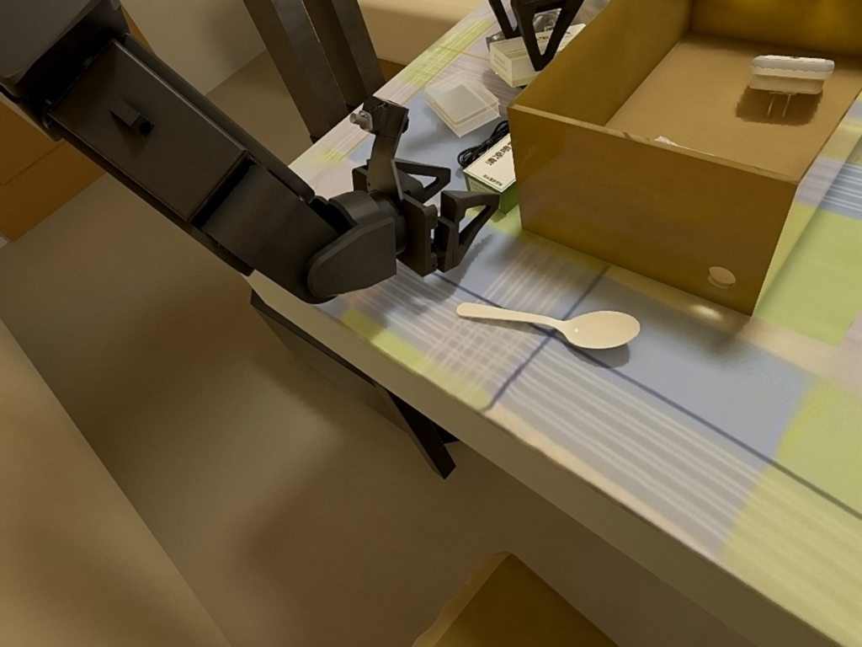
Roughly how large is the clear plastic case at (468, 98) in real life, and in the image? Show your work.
True span ≈ 6.3 cm
Opposite edges: (437, 114), (487, 89)
Apparent span = sqrt((487 - 437)^2 + (114 - 89)^2) = 56 px
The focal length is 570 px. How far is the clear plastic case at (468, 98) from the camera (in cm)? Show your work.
Distance from the camera = focal length * true span / apparent span = 570 * 6.3 / 56 = 64.1 cm
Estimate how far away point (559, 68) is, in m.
0.468
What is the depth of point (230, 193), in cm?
38.1
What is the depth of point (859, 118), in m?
0.421
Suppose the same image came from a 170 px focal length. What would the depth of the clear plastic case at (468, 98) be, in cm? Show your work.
Distance from the camera = focal length * true span / apparent span = 170 * 6.3 / 56 = 19.1 cm
